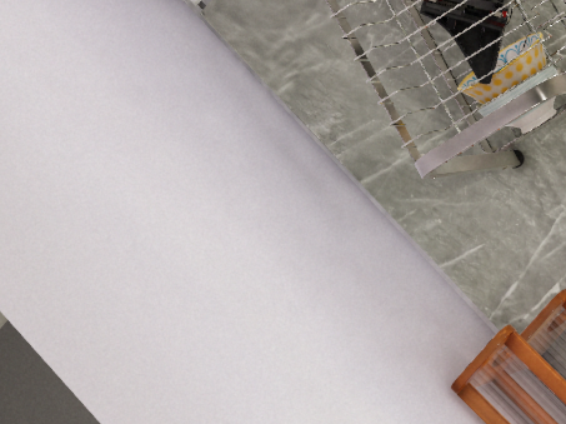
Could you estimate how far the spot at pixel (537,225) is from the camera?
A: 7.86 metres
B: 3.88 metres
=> B
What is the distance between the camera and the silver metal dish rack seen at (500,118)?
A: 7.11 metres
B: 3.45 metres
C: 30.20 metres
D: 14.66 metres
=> B
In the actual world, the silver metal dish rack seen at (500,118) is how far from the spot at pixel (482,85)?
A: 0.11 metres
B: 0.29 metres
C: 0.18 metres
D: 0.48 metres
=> B
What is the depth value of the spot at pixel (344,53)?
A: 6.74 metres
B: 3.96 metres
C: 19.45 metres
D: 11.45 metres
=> B
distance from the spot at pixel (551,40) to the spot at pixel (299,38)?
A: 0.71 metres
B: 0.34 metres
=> B
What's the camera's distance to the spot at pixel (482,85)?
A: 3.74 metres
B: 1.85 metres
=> A
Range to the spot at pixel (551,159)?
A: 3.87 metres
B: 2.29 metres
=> A
